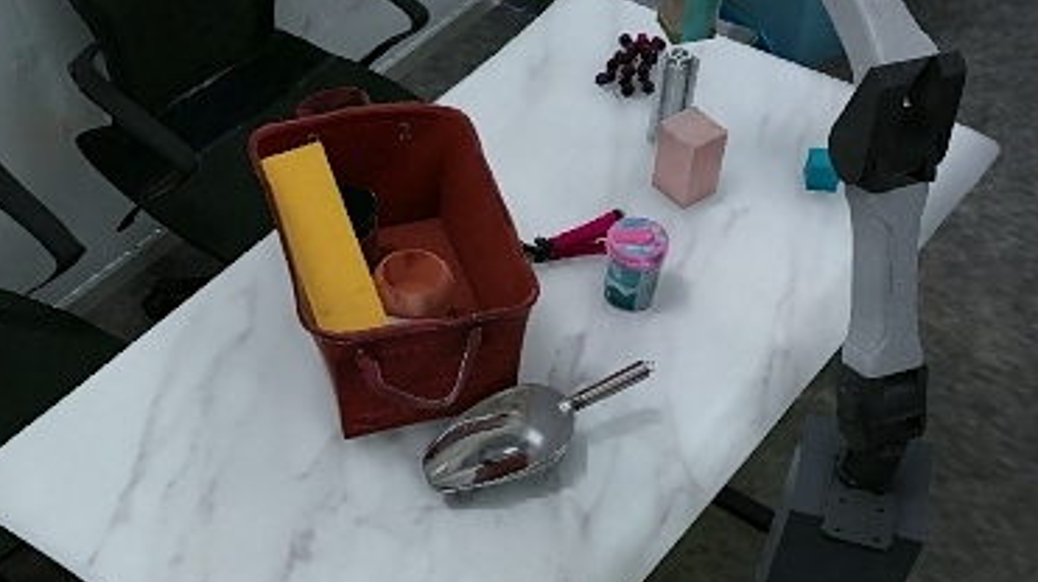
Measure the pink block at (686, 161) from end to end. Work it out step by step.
Real span ~ 12.5 cm
Edge pixels: (677, 206), (698, 109)
Span in the image = sqrt((698 - 677)**2 + (206 - 109)**2) = 99 px
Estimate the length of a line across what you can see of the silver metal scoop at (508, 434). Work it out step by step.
Real span ~ 25.9 cm
Edge pixels: (423, 469), (645, 380)
Span in the image = sqrt((645 - 423)**2 + (469 - 380)**2) = 239 px
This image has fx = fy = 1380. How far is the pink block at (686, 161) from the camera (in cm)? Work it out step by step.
Distance = focal length * real span / span in the image = 1380 * 12.5 / 99 = 174.2 cm
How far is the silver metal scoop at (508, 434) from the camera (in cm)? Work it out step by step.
Distance = focal length * real span / span in the image = 1380 * 25.9 / 239 = 149.5 cm
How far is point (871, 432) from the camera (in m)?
1.429
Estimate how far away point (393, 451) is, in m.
1.497
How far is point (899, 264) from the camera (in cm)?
132.6
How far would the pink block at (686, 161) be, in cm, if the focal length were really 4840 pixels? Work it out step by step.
Distance = focal length * real span / span in the image = 4840 * 12.5 / 99 = 611.1 cm
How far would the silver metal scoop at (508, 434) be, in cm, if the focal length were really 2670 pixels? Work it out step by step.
Distance = focal length * real span / span in the image = 2670 * 25.9 / 239 = 289.3 cm
